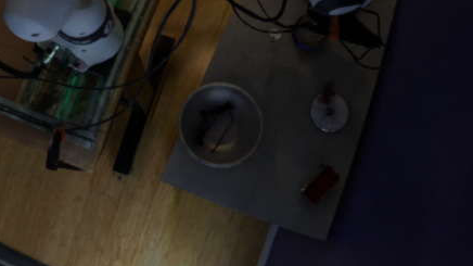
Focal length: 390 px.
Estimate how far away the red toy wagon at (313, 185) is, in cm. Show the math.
True size ≈ 10.0 cm
Endpoints: (304, 196), (331, 167)
Size in pixels = √((331 − 304)² + (196 − 167)²) = 40 px
Distance from the camera = focal length × true size / size in pixels = 390 × 10.0 / 40 = 97.5 cm
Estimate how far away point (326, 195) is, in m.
0.975
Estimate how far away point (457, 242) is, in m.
0.509
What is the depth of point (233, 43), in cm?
101.2
